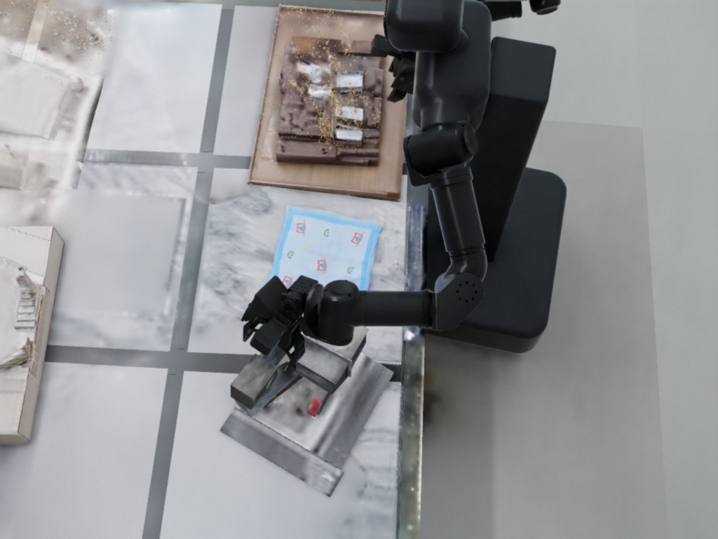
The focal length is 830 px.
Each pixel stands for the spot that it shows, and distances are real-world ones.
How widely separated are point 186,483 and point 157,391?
0.245 metres

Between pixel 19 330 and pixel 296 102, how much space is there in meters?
0.975

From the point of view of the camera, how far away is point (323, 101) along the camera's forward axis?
7.850 ft

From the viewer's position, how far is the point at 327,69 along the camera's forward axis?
2.437 m

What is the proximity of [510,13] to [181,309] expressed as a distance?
1.147 meters

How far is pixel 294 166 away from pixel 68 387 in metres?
0.844

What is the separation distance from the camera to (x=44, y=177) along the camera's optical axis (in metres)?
2.335

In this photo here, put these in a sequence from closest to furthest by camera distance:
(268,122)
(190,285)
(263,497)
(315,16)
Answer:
(263,497)
(190,285)
(268,122)
(315,16)

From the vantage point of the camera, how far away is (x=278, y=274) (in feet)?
7.232

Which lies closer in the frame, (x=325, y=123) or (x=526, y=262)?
(x=325, y=123)

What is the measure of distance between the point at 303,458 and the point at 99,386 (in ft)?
1.807

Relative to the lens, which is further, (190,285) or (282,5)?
(282,5)

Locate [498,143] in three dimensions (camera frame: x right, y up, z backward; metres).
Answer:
(0.326, 0.295, -1.939)

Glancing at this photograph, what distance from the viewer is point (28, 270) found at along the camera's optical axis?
6.948ft

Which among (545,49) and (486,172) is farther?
(486,172)

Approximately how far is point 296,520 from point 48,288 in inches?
34.28

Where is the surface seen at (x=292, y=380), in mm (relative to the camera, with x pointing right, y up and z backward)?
(-164, -272, -2028)

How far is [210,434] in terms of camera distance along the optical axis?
6.670 ft

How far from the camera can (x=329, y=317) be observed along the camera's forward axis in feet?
5.556

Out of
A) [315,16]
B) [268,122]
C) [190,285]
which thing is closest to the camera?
[190,285]

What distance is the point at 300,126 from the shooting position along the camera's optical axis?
235.9cm

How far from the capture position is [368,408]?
2052 millimetres

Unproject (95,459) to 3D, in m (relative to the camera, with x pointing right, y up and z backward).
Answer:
(-0.639, -0.459, -2.007)
